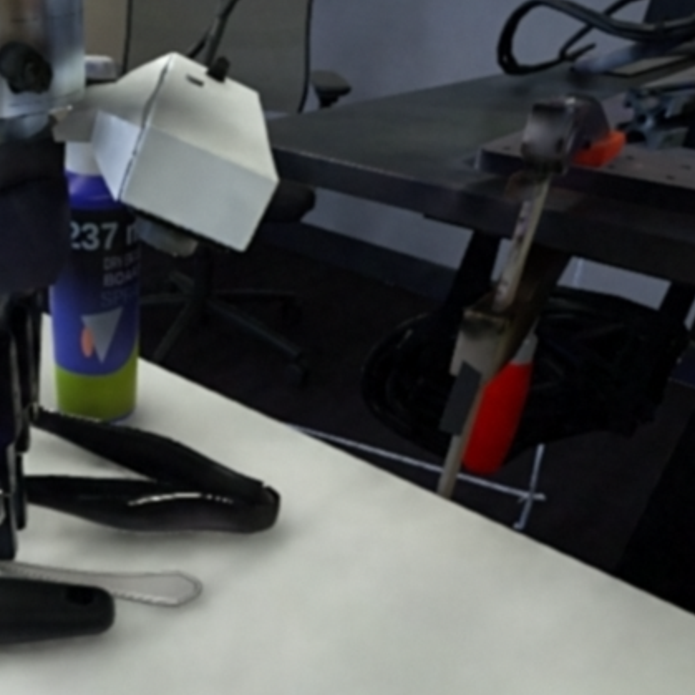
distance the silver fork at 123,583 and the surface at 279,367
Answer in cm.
Best guess: 186.5 cm.
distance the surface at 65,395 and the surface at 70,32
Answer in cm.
Best guess: 25.3 cm.
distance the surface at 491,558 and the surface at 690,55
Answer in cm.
Best guess: 72.9 cm.
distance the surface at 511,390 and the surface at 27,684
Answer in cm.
Best guess: 31.7 cm.
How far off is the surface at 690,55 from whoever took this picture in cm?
Depth: 96.6 cm.
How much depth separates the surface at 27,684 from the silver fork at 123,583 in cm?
Approximately 5.8 cm.
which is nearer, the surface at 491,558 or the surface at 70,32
That's the surface at 70,32.
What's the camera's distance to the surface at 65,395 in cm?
Its depth is about 43.9 cm.
